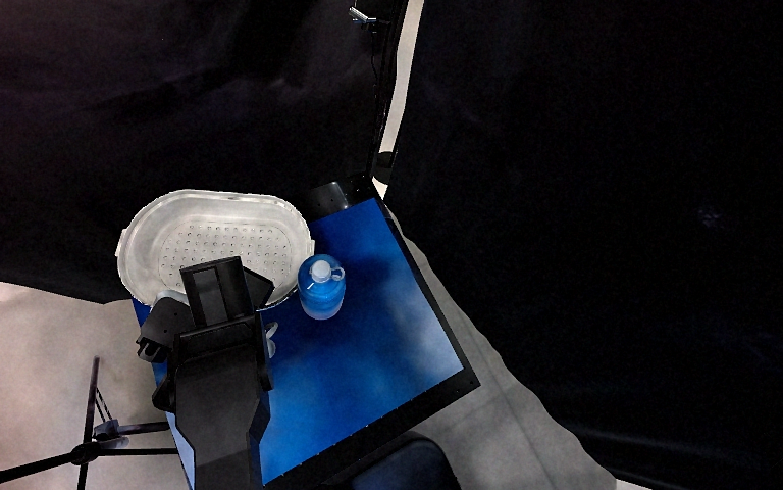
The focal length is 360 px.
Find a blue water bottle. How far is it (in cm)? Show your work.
Location: (319, 310)
Endpoints: (301, 303), (342, 301)
Apparent size = sqrt((342 - 301)^2 + (303 - 301)^2) = 41 px
Physical size ≈ 6.5 cm
Depth = focal length * physical size / apparent size = 360 * 6.5 / 41 = 57.1 cm
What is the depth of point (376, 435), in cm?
61.4
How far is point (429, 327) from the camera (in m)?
0.695
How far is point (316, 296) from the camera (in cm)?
50.0
